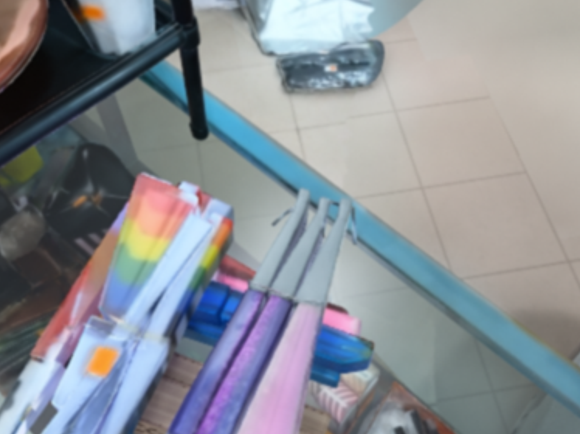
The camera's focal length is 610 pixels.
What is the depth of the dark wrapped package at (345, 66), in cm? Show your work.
True size ≈ 32.3 cm
Endpoints: (285, 79), (383, 59)
Size in the image = √((383 - 285)² + (79 - 59)²) = 100 px
Distance = focal length · true size / size in the image = 610 · 32.3 / 100 = 197.0 cm
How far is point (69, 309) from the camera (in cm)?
44.4
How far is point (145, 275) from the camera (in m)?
0.423
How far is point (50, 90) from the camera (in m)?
0.486
